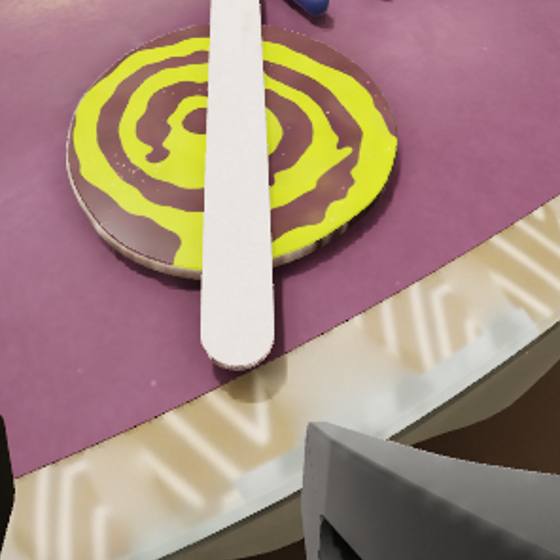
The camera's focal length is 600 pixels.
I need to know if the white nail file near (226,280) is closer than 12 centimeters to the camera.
no
